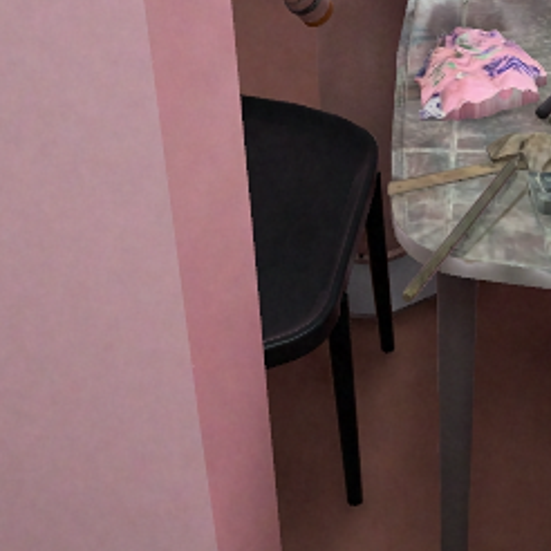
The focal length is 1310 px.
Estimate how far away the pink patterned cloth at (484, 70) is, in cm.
171.5
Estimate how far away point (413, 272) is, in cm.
261.3
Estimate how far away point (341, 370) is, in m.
2.01
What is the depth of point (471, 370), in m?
1.75
